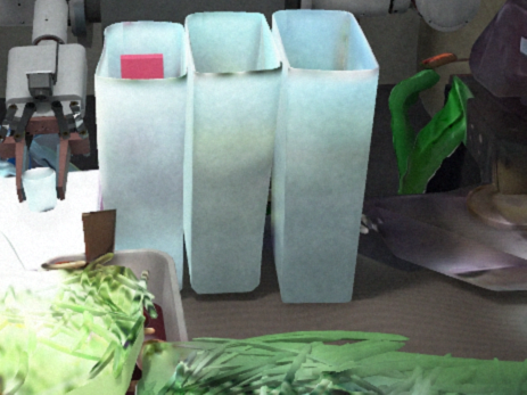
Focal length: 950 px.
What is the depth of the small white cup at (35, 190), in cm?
91.9
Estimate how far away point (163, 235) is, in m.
0.900
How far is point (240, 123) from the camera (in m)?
0.831
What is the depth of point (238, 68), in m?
0.969
